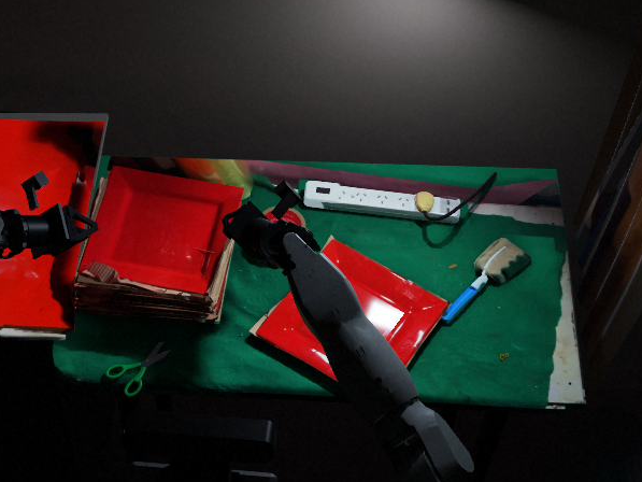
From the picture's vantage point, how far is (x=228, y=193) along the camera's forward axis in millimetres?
2208

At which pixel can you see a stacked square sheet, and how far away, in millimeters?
(203, 307), 2100 millimeters

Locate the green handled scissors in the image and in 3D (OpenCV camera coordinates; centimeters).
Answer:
[154, 358], at (-29.2, 20.6, 209.2)

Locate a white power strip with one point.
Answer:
[382,206]

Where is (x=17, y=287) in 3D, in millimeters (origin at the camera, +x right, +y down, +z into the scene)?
(-537, 83, 2113)

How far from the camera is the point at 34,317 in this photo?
6.817 ft

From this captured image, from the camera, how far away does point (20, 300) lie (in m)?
2.10

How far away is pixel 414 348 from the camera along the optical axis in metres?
2.12

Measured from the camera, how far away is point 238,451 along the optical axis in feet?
4.47

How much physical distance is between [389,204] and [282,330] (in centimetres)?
34.7

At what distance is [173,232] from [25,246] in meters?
0.28

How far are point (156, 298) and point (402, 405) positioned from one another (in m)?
0.50

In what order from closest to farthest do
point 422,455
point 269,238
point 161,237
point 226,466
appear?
point 226,466 < point 422,455 < point 269,238 < point 161,237

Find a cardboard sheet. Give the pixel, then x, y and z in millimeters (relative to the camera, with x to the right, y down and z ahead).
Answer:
(102, 275), at (-379, 61, 2071)

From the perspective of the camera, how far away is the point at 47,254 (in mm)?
2075

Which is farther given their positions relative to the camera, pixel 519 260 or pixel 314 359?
pixel 519 260

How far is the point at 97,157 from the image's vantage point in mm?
2299

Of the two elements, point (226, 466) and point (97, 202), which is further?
point (97, 202)

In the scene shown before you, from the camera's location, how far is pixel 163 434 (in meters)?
1.36

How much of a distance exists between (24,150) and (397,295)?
77.1cm

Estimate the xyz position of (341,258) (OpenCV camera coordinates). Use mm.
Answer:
(38, 33, 2230)

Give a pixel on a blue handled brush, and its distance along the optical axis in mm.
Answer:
(504, 255), 2237 mm
